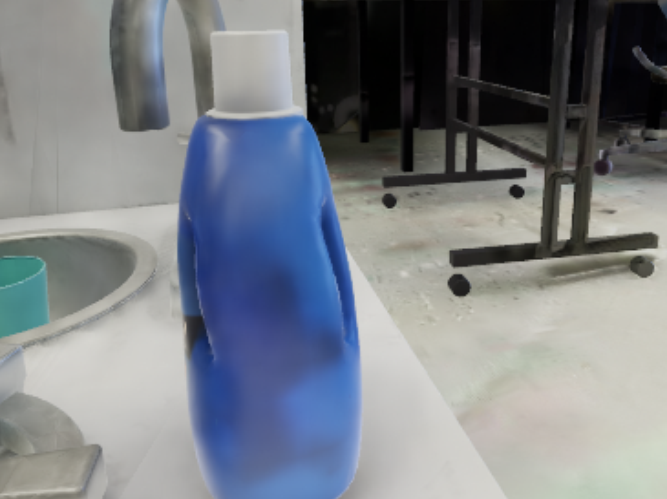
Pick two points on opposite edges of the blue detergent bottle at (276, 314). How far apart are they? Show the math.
True span ≈ 4.5 cm
Edges: (182, 322), (356, 309)
Span in pixels = √((356 - 182)² + (322 - 309)²) = 174 px
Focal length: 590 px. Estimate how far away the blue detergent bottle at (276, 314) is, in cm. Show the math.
Depth = focal length × true span / span in pixels = 590 × 4.5 / 174 = 15.3 cm
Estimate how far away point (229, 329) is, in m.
0.14
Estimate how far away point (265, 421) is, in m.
0.14
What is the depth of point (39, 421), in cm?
18.3
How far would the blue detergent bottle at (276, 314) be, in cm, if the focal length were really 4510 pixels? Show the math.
Depth = focal length × true span / span in pixels = 4510 × 4.5 / 174 = 116.6 cm
